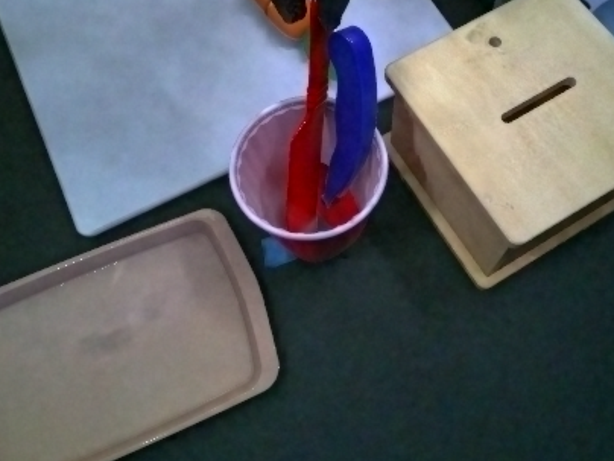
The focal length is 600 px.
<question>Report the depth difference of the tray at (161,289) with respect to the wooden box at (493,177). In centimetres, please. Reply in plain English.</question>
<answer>The tray at (161,289) sits 10.9cm further back.</answer>
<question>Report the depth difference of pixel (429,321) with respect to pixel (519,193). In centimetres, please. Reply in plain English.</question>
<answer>Pixel (429,321) sits 8.8cm further back.</answer>
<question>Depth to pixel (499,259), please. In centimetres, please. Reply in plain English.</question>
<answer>Somewhere near 40.0cm.</answer>
